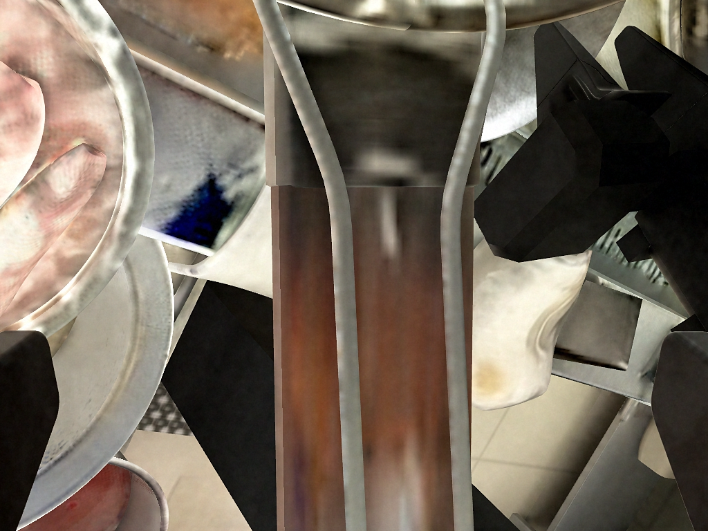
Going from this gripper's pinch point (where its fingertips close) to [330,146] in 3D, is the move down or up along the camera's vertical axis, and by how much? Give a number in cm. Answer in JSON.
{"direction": "up", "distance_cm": 3.0}

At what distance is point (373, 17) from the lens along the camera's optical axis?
0.413ft

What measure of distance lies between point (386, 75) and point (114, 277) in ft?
1.298

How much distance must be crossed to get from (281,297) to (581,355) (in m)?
0.396

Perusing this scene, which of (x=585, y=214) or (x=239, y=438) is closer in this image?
(x=585, y=214)

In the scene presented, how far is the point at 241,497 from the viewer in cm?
72.4

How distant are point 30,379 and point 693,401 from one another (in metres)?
0.067

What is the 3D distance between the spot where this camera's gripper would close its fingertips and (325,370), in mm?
53

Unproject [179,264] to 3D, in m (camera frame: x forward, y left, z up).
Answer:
(0.394, 0.097, 0.001)

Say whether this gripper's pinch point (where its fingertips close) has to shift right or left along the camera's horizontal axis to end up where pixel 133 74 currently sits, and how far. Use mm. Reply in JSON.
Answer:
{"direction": "left", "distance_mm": 77}

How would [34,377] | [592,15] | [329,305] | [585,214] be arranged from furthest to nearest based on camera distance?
[592,15] → [585,214] → [329,305] → [34,377]

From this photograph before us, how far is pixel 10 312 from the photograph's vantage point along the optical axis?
0.274 metres

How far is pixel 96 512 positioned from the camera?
64.2 cm

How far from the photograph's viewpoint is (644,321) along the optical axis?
0.576 m

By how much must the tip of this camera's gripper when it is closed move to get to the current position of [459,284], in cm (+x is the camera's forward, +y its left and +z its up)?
(4.1, -1.8, 0.9)

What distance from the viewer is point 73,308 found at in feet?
0.913

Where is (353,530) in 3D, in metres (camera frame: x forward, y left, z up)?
(0.112, 0.000, -0.042)

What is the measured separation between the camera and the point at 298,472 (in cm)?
13.4

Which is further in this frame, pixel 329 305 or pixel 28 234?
pixel 28 234

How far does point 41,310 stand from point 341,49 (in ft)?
0.655

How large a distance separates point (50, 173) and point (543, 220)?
172mm

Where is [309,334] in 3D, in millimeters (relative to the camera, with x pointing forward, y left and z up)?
(131, 8, -13)

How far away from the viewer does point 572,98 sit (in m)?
0.285

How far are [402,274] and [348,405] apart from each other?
0.035 m

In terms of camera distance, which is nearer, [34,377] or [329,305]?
[34,377]

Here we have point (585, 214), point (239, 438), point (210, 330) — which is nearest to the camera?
point (585, 214)

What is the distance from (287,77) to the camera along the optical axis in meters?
0.105
